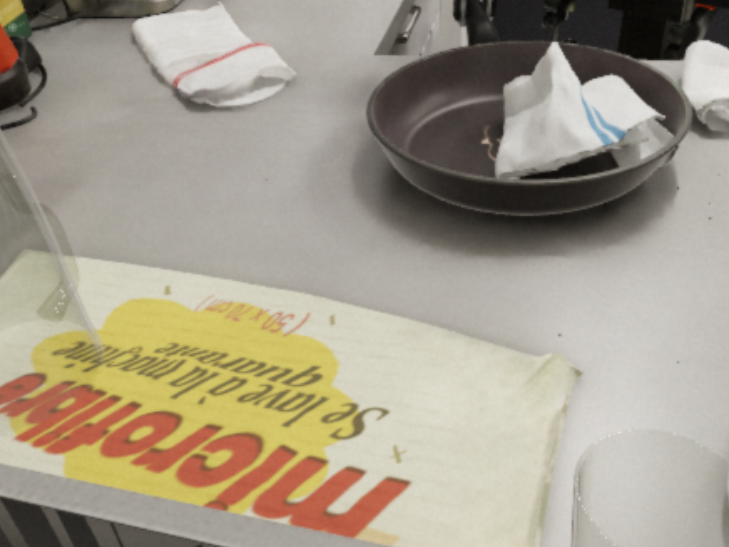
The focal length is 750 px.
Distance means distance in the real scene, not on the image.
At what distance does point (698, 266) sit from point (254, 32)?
2.480ft

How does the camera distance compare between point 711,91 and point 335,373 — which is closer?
point 335,373

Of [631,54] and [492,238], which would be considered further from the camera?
[631,54]

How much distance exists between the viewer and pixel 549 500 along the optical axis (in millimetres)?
477

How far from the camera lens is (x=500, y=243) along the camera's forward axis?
686 mm

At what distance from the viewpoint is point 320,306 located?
0.620 meters

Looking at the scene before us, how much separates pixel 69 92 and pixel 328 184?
1.527 ft

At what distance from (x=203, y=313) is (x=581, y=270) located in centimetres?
32.2

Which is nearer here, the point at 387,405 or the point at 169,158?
the point at 387,405

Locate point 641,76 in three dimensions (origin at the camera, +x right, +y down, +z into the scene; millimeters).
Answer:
(292, -210, 822)

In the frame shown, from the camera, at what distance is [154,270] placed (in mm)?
672

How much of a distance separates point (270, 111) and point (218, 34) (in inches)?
10.44

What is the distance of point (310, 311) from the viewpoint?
616 millimetres

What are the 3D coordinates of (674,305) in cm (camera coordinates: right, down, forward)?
(24.3, 2.5, 61.1)

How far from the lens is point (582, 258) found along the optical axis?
0.663 meters

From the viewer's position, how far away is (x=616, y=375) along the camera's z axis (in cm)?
55.6

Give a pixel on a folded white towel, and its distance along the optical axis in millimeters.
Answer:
(711, 74), 867 millimeters

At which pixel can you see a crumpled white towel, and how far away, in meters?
[597,121], 0.737 meters

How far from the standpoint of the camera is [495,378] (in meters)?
0.549
